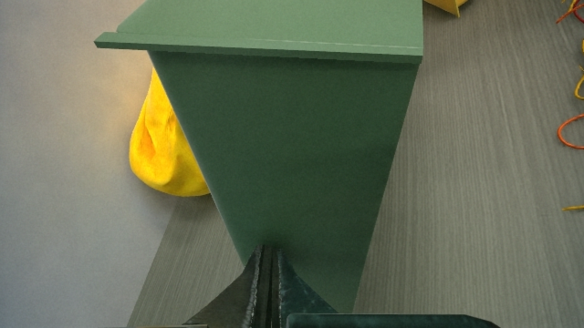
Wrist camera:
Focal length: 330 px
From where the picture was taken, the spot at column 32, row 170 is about 31.0 cm away.
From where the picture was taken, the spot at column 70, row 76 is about 34.9 cm away.
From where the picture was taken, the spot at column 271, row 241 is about 13.7 cm away.
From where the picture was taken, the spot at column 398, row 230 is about 26.7 cm away.
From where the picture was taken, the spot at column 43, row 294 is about 30.6 cm away.
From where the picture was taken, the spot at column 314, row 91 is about 7.1 cm away.
